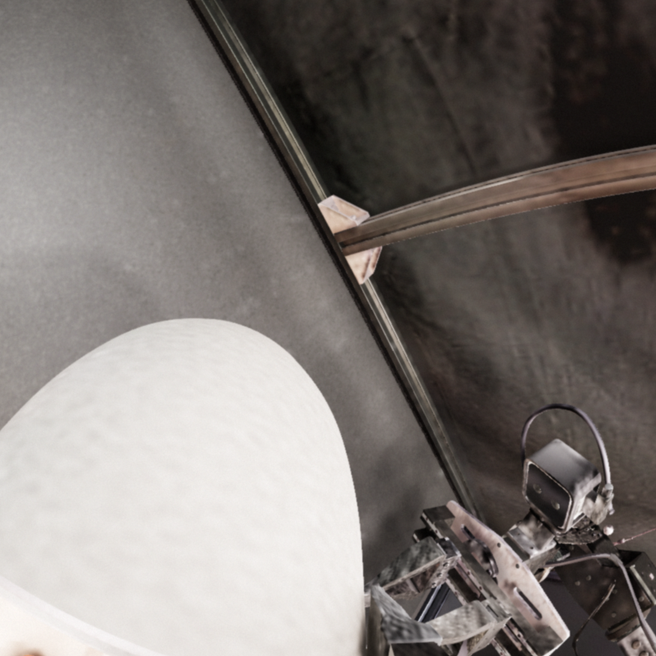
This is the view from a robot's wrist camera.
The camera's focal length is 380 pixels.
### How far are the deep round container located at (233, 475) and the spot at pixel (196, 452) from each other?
approximately 8mm

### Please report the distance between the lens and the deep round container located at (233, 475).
approximately 64mm

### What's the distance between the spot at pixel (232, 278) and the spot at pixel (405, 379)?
approximately 186mm

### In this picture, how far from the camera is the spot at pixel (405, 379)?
approximately 344mm

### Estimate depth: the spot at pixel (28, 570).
approximately 33mm

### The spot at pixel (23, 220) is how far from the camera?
approximately 153mm

